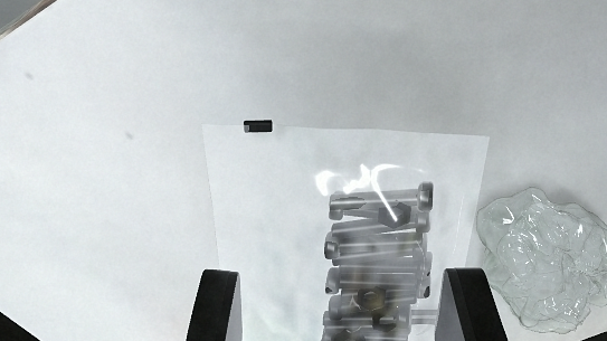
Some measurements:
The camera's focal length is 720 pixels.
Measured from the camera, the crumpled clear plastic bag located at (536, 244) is 31.4 centimetres away.
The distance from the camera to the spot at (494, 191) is 32.2 centimetres.
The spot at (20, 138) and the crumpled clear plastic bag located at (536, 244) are 22.4 centimetres apart.
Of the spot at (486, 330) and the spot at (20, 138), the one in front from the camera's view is the spot at (486, 330).
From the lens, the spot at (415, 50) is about 27.8 centimetres away.
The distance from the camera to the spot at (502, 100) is 29.2 centimetres.
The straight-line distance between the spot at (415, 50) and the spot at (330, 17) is 3.6 centimetres.
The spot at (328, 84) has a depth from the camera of 28.7 centimetres.
